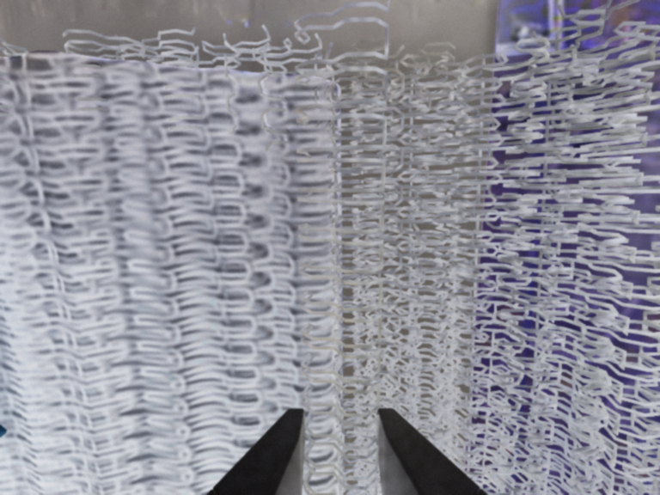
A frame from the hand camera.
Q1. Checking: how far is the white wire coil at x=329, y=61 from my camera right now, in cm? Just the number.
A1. 7.3

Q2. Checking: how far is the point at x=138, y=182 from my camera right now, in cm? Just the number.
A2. 10.6

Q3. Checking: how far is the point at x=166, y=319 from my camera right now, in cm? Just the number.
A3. 11.3

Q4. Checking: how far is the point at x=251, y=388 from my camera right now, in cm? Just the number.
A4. 11.8

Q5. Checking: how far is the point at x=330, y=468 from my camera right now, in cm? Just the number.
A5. 12.4

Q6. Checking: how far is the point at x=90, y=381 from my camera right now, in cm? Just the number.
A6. 11.3

